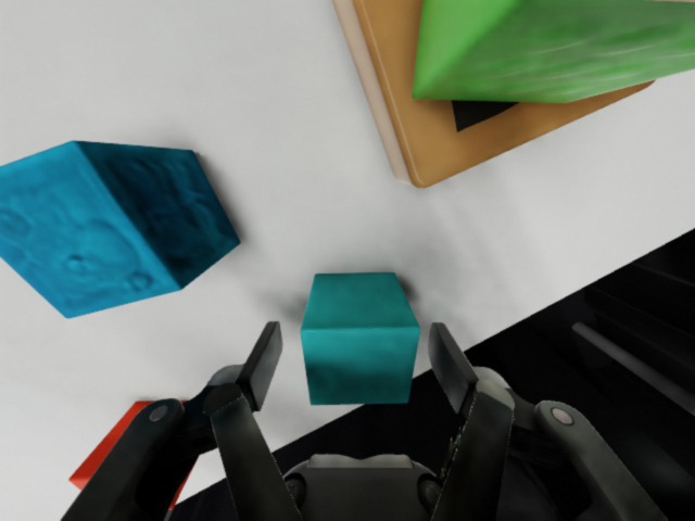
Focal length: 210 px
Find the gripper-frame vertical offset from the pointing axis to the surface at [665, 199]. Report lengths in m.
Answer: up 0.071
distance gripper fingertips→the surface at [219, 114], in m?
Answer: 0.132
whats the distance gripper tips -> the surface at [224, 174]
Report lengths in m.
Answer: 0.113
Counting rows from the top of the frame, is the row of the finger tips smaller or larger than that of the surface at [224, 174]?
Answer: larger
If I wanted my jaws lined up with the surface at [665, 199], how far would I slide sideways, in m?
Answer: right 0.184
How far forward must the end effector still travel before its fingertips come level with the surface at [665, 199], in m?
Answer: 0.023
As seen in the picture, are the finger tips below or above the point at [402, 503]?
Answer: above
